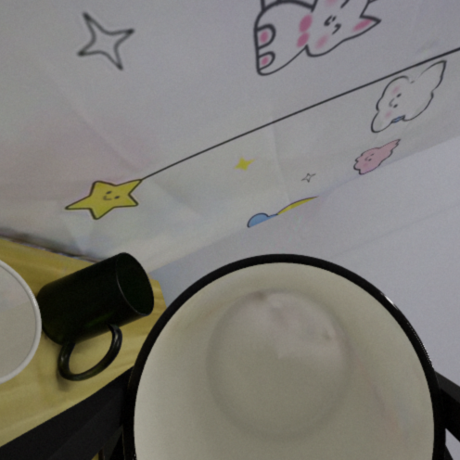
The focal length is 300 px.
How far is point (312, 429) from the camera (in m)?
0.151
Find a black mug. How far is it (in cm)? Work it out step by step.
Position in the image: (64, 320)
Endpoints: (80, 270), (116, 356)
Apparent span = sqrt((116 - 80)^2 + (356 - 270)^2) = 93 px
Real span: about 10.5 cm
Depth = focal length * real span / apparent span = 300 * 10.5 / 93 = 33.9 cm
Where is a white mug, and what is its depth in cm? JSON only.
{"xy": [266, 363], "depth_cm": 16.1}
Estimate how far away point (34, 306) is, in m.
0.203
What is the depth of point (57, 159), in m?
0.268
